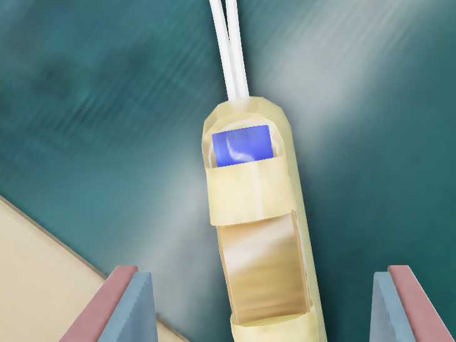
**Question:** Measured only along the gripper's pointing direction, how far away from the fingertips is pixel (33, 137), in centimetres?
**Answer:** 6.9

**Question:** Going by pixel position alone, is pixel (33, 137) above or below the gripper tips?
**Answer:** above

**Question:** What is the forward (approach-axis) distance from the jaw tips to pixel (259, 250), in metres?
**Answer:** 0.026

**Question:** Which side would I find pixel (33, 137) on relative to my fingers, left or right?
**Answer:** left

